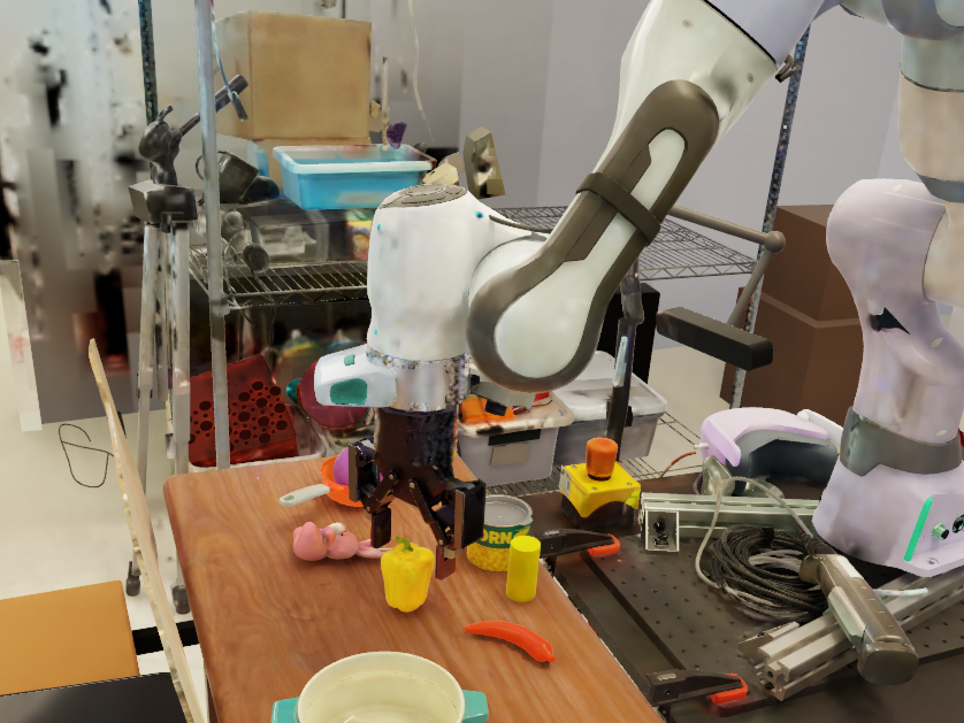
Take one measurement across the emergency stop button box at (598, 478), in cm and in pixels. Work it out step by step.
True size ≈ 11.1 cm
Edges: (593, 439), (605, 528)
Apparent size = √((605 − 593)² + (528 − 439)²) = 90 px
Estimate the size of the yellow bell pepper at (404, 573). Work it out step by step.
True size ≈ 6.3 cm
Edges: (396, 607), (412, 542)
Apparent size = √((412 − 396)² + (607 − 542)²) = 67 px
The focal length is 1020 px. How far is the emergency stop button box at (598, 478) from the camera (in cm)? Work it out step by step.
Depth = focal length × true size / apparent size = 1020 × 11.1 / 90 = 125.8 cm
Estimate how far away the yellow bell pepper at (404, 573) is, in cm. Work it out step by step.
Depth = focal length × true size / apparent size = 1020 × 6.3 / 67 = 95.9 cm
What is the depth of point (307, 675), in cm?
88.6
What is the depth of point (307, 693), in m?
0.783
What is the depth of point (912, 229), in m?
0.993
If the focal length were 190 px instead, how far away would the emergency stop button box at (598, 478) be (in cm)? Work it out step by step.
Depth = focal length × true size / apparent size = 190 × 11.1 / 90 = 23.4 cm
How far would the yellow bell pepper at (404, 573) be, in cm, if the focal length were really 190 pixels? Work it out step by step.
Depth = focal length × true size / apparent size = 190 × 6.3 / 67 = 17.9 cm
